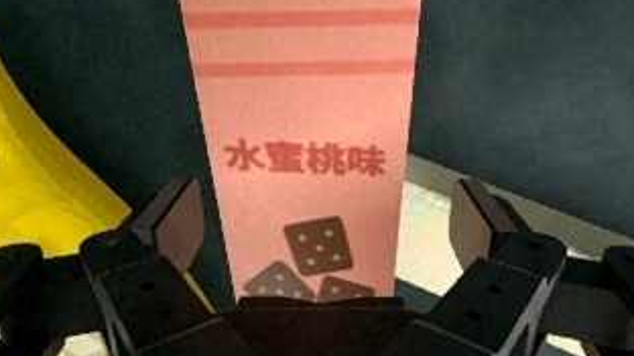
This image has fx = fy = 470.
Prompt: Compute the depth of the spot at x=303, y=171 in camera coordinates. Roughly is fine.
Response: Approx. 0.13 meters.

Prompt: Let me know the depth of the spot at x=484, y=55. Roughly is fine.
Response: Approx. 0.16 meters.

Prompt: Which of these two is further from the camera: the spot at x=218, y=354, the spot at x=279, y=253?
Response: The spot at x=279, y=253.

